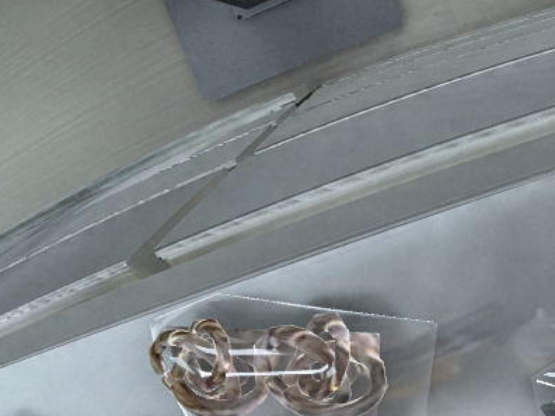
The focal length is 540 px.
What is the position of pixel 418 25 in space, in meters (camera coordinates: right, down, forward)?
(0.304, -0.416, 1.139)

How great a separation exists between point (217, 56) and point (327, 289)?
1147 mm

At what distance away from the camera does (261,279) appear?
0.415 ft

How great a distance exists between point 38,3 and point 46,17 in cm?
4.9

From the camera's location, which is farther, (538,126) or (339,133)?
(339,133)

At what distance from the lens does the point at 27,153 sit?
1.38m

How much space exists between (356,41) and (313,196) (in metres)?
1.02

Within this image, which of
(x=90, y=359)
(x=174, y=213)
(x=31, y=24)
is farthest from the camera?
(x=31, y=24)

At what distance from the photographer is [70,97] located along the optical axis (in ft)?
4.33

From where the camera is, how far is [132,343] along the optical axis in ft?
0.45

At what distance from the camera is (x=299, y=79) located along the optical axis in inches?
48.00

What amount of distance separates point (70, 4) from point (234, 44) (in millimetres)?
460

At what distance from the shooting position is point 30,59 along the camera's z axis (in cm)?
130.6

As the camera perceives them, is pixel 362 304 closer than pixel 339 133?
Yes

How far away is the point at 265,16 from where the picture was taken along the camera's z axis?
115.8 cm

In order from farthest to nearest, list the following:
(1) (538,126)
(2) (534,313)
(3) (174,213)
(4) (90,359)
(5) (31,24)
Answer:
(5) (31,24), (3) (174,213), (1) (538,126), (4) (90,359), (2) (534,313)

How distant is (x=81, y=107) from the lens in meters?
1.32

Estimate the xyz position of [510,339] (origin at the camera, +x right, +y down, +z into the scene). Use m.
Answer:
(0.057, 0.032, 0.121)

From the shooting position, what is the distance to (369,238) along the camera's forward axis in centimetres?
11.9

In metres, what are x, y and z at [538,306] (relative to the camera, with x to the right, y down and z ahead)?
(0.063, 0.023, 0.117)

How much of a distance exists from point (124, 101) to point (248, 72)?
0.33 meters

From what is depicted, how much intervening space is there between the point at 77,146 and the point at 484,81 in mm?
1244
